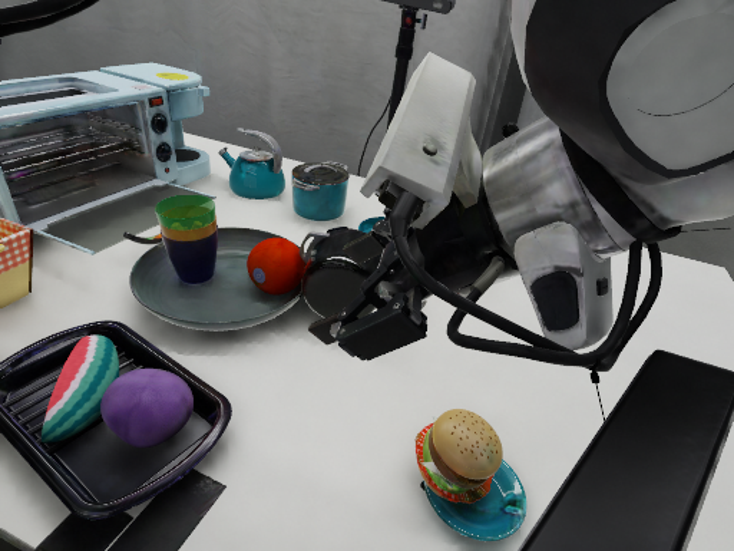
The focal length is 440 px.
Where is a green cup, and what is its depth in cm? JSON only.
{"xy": [168, 214], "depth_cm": 63.2}
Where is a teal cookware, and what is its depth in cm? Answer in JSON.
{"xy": [242, 171], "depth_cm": 90.9}
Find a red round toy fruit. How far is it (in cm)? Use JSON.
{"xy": [270, 269], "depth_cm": 61.9}
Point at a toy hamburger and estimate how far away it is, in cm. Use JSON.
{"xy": [445, 467], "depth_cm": 39.2}
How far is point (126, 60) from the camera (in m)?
1.610
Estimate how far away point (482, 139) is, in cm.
139.3
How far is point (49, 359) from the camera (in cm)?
49.4
